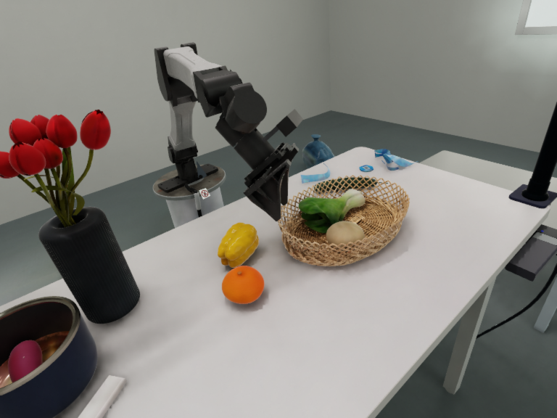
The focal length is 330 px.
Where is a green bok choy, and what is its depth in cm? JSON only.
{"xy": [318, 211], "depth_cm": 71.3}
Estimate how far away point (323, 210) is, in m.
0.72
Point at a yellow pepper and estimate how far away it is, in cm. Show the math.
Pixel: (245, 236)
Opposite edges: (221, 261), (254, 227)
Span in pixels = √((254 − 221)² + (261 − 227)²) = 47 px
True span ≈ 9.5 cm
Distance = focal length × true span ÷ span in pixels = 330 × 9.5 ÷ 47 = 66.7 cm
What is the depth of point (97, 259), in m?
0.52
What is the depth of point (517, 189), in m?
0.80
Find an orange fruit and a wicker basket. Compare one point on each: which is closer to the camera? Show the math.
Orange fruit: at (234, 287), depth ≈ 56.0 cm
Wicker basket: at (369, 218), depth ≈ 75.7 cm
Compare the depths: 56.0 < 75.7
Closer to the camera: orange fruit
